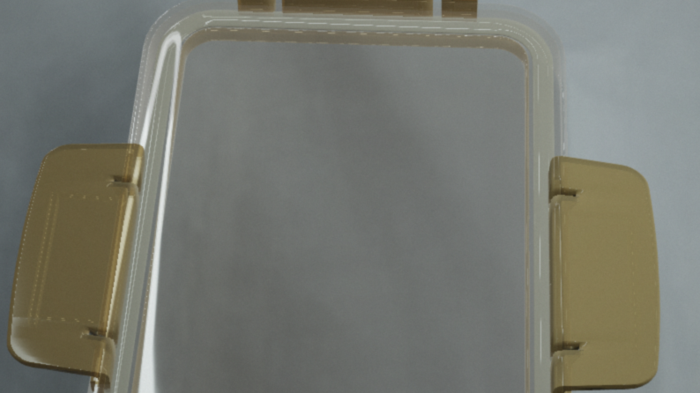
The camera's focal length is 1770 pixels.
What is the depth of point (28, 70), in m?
0.475
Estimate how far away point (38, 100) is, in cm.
47.0
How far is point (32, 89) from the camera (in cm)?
47.2
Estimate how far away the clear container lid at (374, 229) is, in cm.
42.2
